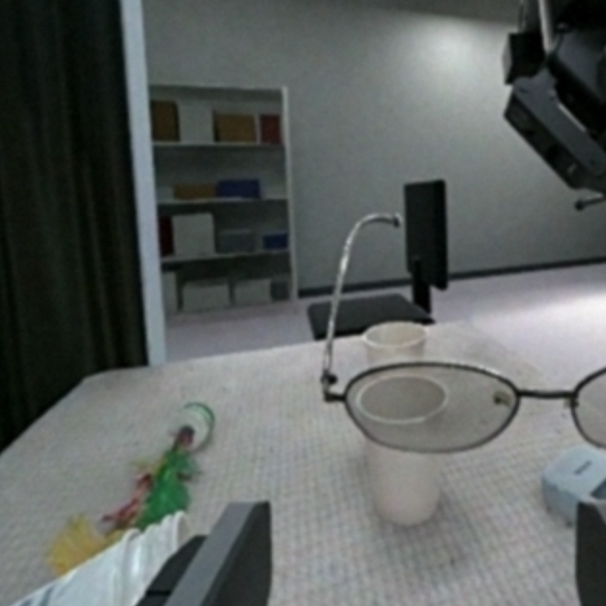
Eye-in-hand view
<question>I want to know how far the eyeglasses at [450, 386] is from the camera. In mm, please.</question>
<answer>roughly 112 millimeters</answer>
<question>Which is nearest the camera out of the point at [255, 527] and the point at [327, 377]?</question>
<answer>the point at [255, 527]</answer>
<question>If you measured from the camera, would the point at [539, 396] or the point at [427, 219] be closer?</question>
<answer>the point at [539, 396]</answer>
